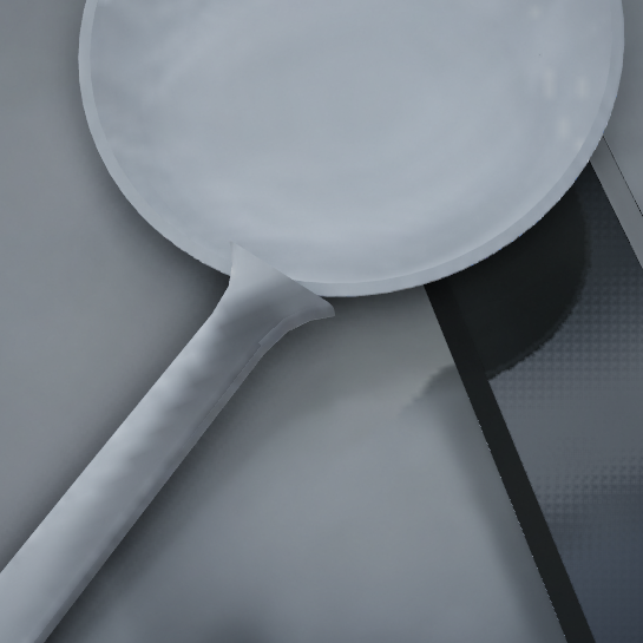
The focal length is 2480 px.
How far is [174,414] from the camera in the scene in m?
0.50

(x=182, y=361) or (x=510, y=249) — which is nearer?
(x=182, y=361)

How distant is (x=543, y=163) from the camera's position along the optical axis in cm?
53.2

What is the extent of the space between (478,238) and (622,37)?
5.2cm

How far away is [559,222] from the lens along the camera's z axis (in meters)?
0.55

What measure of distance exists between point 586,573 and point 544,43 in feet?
0.40

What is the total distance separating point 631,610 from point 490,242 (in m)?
0.08

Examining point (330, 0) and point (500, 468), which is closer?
point (500, 468)

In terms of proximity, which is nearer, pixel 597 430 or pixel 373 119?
pixel 597 430

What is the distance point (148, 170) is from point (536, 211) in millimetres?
86

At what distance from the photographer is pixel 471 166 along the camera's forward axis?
1.787 feet

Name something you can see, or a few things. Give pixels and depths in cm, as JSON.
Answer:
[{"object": "white round utensil", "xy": [321, 115], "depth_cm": 55.6}]

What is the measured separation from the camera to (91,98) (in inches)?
20.87

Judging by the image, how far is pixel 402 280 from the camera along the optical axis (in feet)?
1.67

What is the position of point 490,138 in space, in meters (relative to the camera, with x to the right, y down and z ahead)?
(0.037, -0.040, 0.547)

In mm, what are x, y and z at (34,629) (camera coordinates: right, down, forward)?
(-56, 60, 483)

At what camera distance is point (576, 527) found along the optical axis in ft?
1.66

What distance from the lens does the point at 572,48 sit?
21.24 inches
